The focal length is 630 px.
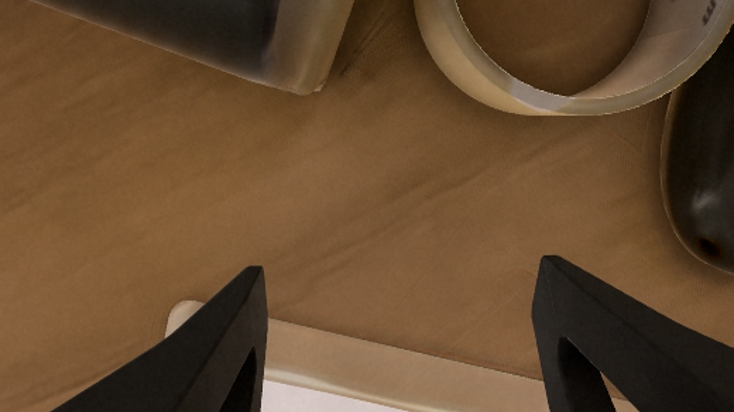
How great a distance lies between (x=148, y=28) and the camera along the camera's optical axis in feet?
0.262

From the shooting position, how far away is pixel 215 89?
0.738ft

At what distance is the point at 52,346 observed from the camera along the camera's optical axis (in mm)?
237

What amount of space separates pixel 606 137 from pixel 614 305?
0.519 feet

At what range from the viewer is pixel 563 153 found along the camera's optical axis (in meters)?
0.232

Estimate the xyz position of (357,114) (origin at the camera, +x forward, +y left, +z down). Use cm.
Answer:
(22.8, 0.3, -3.3)

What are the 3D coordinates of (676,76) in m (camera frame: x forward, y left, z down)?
(0.179, -0.087, -0.037)

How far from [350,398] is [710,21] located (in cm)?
17.2

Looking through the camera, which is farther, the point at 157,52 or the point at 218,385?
the point at 157,52

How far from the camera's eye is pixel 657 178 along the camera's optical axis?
234 millimetres

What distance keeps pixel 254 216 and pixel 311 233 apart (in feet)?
0.071

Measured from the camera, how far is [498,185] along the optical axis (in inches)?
9.16

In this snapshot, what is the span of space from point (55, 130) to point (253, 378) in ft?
0.535

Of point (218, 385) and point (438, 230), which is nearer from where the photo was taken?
point (218, 385)

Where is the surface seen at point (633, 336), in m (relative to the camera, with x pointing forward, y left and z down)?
(0.079, -0.033, 0.016)

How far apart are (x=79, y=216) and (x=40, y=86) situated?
0.160ft

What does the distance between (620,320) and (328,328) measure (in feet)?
0.545

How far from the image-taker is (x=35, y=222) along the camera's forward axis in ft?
0.756

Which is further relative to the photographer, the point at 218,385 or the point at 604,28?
the point at 604,28

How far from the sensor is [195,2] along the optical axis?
7.2 cm

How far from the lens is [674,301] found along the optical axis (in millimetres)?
241
